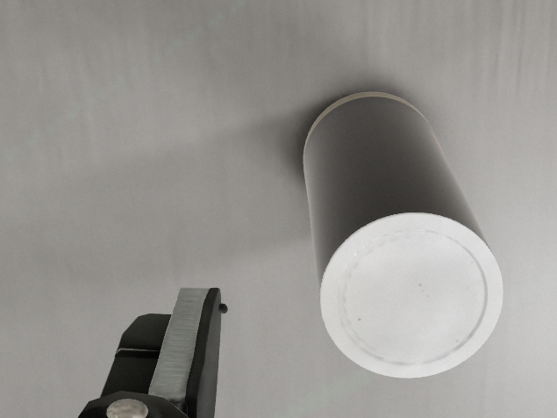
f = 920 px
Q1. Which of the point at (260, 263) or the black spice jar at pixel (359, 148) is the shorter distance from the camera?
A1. The black spice jar at pixel (359, 148).

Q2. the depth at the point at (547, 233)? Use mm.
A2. 294 mm.

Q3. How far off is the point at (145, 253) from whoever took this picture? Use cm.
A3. 29.6 cm.

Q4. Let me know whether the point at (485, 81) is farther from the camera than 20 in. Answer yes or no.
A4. No.

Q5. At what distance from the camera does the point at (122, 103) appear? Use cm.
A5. 27.6 cm.

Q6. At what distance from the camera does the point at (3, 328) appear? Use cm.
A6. 30.7 cm.

